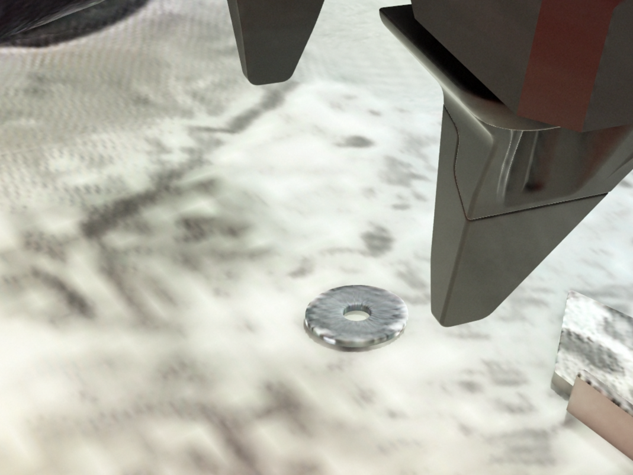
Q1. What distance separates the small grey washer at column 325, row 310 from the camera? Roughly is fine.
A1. about 30 cm

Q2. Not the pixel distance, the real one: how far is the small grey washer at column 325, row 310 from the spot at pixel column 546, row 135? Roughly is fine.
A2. about 11 cm

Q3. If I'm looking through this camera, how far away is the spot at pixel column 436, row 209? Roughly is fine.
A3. about 22 cm

